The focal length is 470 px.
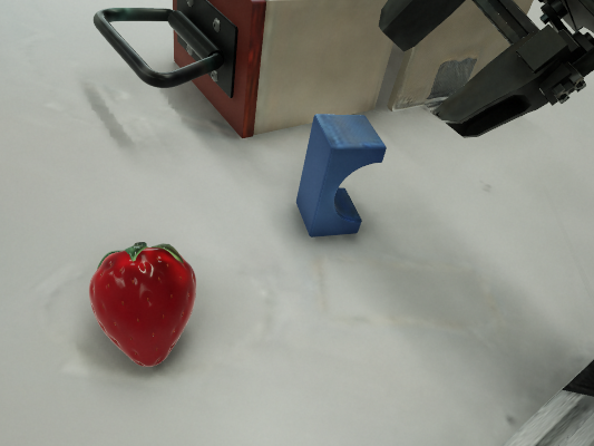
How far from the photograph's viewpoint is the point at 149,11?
0.324 meters

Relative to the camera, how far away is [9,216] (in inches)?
9.18

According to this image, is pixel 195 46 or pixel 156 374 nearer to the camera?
pixel 156 374

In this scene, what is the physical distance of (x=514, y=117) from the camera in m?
0.192

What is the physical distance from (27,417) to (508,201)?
0.292 metres

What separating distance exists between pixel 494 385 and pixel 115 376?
0.528ft

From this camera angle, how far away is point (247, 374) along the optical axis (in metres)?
0.192

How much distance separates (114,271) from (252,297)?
69mm

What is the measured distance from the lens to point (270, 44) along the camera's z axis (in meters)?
0.279

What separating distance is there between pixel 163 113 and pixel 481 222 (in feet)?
0.731

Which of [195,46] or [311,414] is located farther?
[195,46]

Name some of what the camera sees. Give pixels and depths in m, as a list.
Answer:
- blue block [340, 134]: 0.223 m
- red strawberry [145, 309]: 0.170 m

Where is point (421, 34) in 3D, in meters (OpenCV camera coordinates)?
(0.061, -0.093, 0.226)

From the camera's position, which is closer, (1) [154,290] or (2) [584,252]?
(1) [154,290]

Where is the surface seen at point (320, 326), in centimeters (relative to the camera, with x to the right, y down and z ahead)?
(1.1, 4.8, 21.5)

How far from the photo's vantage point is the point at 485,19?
14.25 inches

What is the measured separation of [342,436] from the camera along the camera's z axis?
179 millimetres

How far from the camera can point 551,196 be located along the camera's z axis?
0.325m
